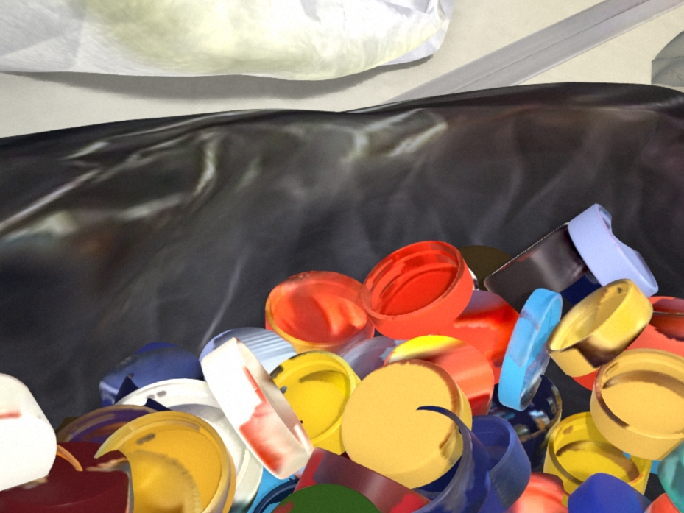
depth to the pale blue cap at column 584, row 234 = 33.2 cm.
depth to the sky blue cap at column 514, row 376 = 31.3 cm.
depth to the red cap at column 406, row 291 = 34.4 cm.
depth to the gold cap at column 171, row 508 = 27.6 cm.
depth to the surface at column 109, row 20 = 44.5 cm.
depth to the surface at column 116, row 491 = 26.9 cm.
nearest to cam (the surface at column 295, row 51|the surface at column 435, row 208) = The surface at column 435, row 208.
